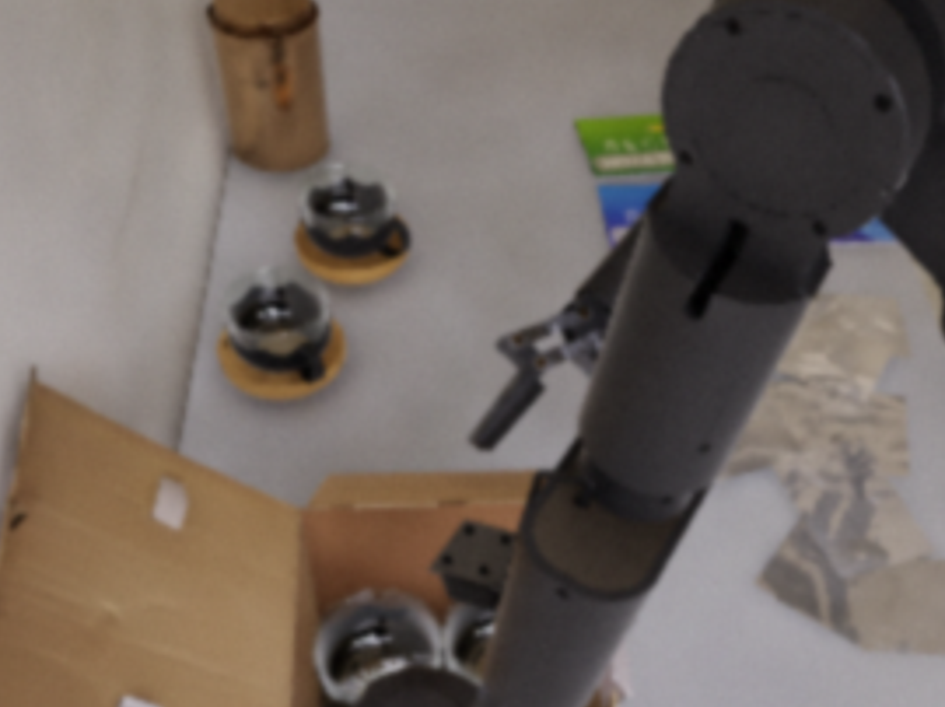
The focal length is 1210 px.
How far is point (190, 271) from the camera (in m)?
0.92
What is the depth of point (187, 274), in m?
0.91
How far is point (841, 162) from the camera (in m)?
0.26
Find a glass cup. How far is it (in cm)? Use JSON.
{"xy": [271, 327], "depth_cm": 91.4}
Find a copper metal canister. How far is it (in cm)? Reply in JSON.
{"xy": [271, 106], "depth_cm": 101.9}
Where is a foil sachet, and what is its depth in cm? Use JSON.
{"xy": [845, 369], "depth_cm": 96.5}
